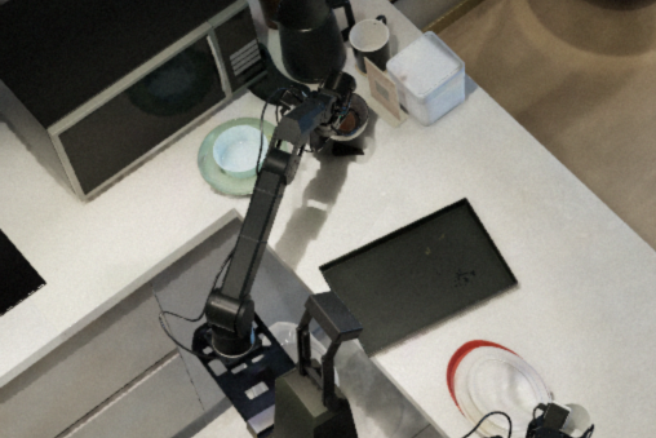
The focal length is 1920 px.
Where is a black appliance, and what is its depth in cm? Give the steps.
Position in the image: (311, 12)
Endpoints: (280, 44), (355, 22)
Apparent size = sqrt((355 - 280)^2 + (44 - 22)^2) = 78 px
Real size ≈ 17.3 cm
Distance from the camera = focal length * real size / apparent size = 1920 * 17.3 / 78 = 425.8 cm
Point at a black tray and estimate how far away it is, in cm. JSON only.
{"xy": [435, 266], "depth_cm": 405.5}
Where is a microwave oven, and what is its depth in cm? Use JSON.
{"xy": [75, 34], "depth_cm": 406.1}
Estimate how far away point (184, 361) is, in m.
4.498
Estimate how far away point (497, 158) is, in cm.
419.2
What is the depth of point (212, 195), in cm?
418.3
